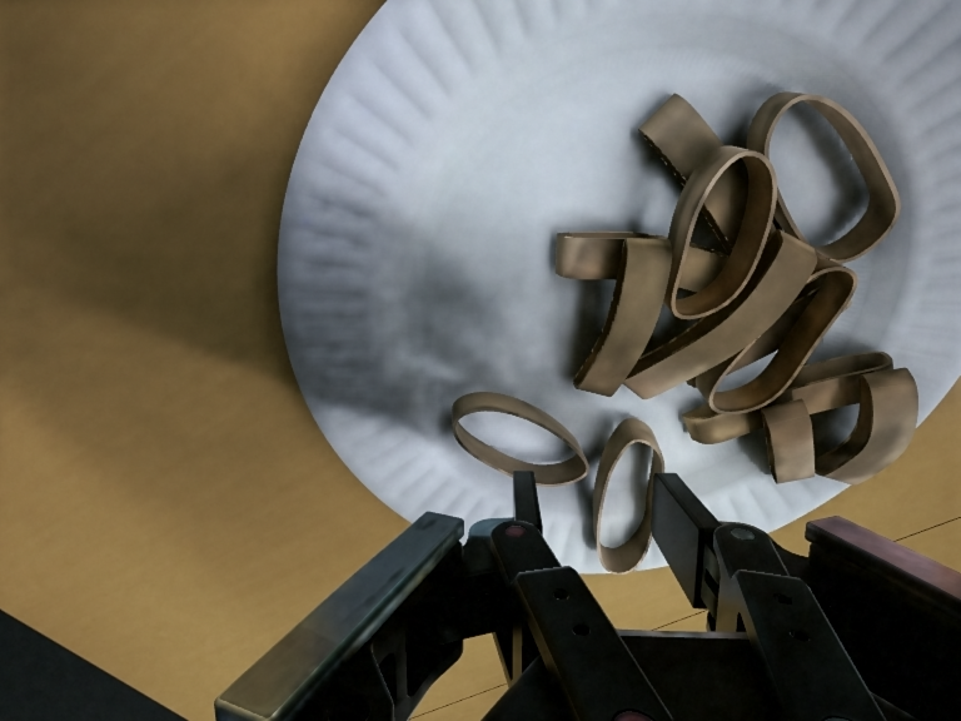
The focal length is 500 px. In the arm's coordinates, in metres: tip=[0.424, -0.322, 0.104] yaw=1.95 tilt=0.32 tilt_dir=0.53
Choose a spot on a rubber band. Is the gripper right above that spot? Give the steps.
Rubber band: pixel (623, 438)
Going straight down, the gripper lands at: (579, 452)
Offset right in the image ≈ 0.017 m
Offset up in the image ≈ 0.004 m
Image right, in the arm's axes = (cos(yaw), sin(yaw)) = (cos(1.95), sin(1.95)) = (-0.370, 0.929)
Image up, in the arm's axes = (-sin(yaw), cos(yaw)) = (-0.929, -0.370)
Move = offset right × image right + offset up × image up = 0.017 × (-0.370, 0.929) + 0.004 × (-0.929, -0.370) = (-0.010, 0.014) m
New position = tip + move = (0.424, -0.322) + (-0.010, 0.014) = (0.414, -0.308) m
Distance to move = √((-0.010)² + 0.014²) = 0.017 m
Lined up (within 0.02 m)? 0.017 < 0.02, so yes
